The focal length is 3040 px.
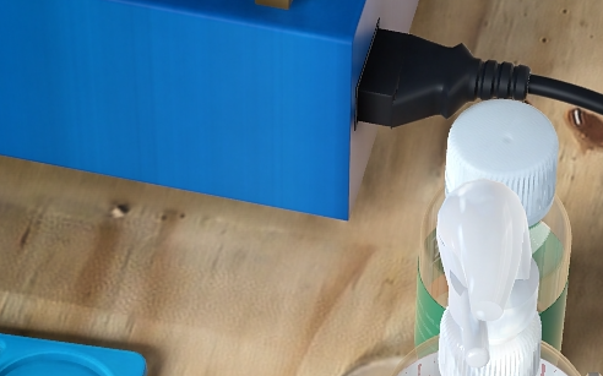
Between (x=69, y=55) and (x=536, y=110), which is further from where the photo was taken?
(x=69, y=55)

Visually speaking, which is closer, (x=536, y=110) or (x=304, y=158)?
(x=536, y=110)

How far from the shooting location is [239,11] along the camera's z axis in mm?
909

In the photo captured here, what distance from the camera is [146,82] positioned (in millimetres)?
936

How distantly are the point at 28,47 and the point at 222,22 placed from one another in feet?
0.222

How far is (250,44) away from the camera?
912mm

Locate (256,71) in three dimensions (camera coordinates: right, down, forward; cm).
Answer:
(-1.4, -3.5, 92.0)

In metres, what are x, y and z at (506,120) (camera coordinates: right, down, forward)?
(0.058, -0.019, 0.862)

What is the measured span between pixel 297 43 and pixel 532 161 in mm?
93

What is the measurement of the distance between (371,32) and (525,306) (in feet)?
0.634

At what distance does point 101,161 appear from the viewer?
969mm

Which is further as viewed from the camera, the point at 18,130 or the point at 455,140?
the point at 18,130

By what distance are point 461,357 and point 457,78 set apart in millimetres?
170

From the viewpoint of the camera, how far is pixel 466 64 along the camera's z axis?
0.930m

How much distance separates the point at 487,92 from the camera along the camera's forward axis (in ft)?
3.049

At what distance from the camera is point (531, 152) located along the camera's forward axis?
2.803ft

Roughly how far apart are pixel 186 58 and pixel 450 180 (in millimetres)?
104

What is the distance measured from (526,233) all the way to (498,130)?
95 mm

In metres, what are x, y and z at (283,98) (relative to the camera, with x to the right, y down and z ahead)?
(-0.005, -0.027, 0.926)

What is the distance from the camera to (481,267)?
0.737 meters

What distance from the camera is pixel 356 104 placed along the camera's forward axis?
92.9 cm
